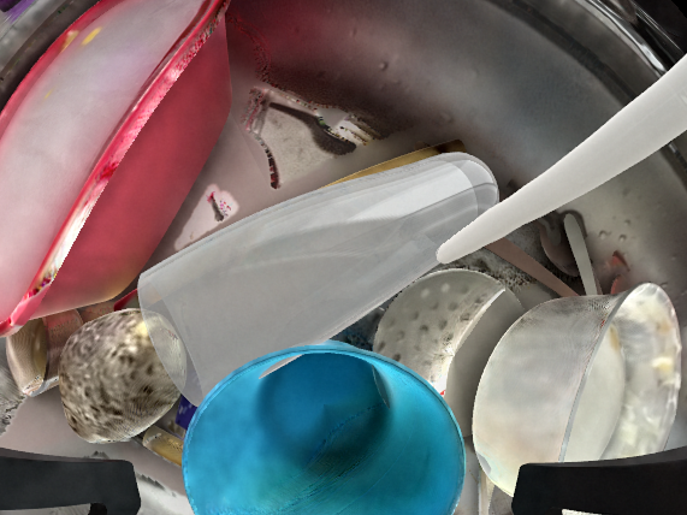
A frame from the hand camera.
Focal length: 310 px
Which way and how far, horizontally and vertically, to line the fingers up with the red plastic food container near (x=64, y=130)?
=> 11.7 cm left, 12.4 cm up
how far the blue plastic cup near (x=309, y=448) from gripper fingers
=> ~10.2 cm
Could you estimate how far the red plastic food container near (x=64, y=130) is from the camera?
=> ~8.7 cm
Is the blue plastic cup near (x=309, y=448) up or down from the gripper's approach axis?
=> down
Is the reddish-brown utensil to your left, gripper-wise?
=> nope
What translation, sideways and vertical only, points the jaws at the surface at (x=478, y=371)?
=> 8.6 cm right, 1.2 cm up
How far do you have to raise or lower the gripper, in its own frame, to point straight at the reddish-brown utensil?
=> 8.6 cm up
